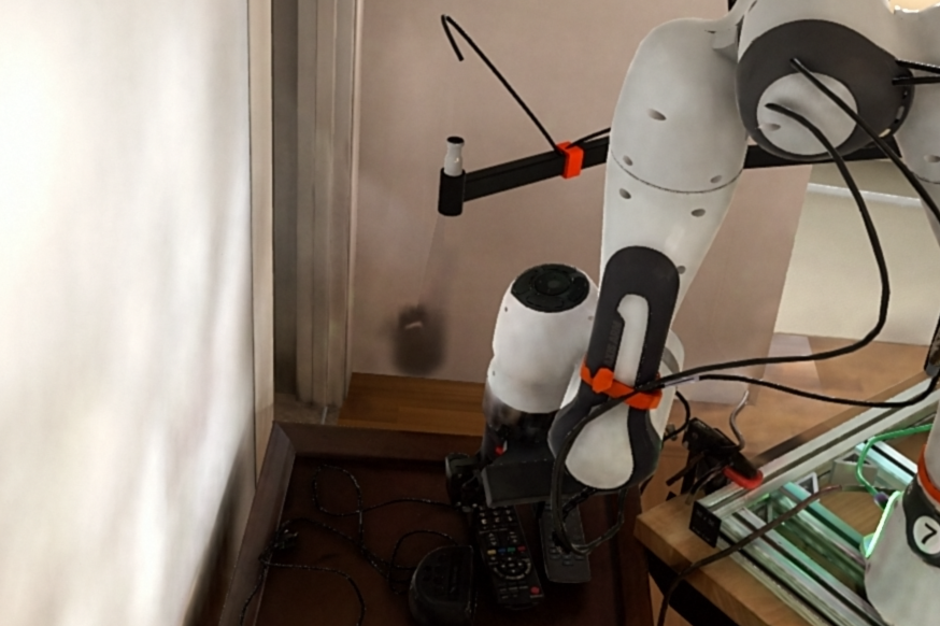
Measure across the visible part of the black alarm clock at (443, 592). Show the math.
Physical size ≈ 7.0 cm
Edge pixels: (408, 592), (476, 592)
Size in the image = 476 - 408 = 68 px
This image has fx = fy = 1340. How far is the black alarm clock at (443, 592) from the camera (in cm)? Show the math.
Depth = focal length × physical size / size in the image = 1340 × 7.0 / 68 = 137.9 cm
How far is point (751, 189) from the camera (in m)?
2.593
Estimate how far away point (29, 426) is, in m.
0.790
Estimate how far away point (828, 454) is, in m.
1.510
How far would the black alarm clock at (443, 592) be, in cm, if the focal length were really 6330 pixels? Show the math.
Depth = focal length × physical size / size in the image = 6330 × 7.0 / 68 = 651.6 cm
